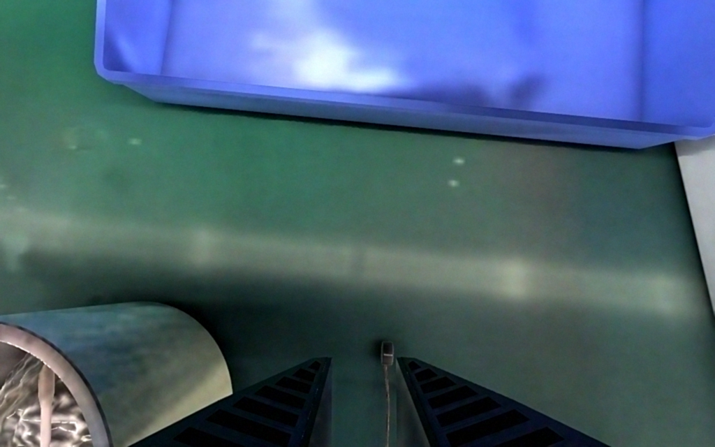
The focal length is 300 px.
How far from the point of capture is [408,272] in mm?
142

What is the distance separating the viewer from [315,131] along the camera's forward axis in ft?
0.485

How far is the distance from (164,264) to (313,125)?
0.096m

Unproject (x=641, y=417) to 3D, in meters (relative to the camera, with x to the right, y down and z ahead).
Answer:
(0.126, 0.086, 0.135)

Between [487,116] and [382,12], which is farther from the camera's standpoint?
[382,12]

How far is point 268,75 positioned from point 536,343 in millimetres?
178

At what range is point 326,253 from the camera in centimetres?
14.2

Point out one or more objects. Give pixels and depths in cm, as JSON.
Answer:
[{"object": "white stick", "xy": [47, 399], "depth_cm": 9.1}]

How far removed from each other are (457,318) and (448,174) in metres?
0.067

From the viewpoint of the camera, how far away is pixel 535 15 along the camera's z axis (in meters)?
0.151

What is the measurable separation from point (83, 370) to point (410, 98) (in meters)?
0.153

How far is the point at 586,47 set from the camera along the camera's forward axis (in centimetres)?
14.9

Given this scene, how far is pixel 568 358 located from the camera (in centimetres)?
13.8

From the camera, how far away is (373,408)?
13.6 centimetres

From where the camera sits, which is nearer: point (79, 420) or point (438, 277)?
point (79, 420)

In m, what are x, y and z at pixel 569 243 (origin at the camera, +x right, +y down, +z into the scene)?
(0.099, 0.009, 0.143)

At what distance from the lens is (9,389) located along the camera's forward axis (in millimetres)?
105

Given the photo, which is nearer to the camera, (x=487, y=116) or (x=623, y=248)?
(x=487, y=116)
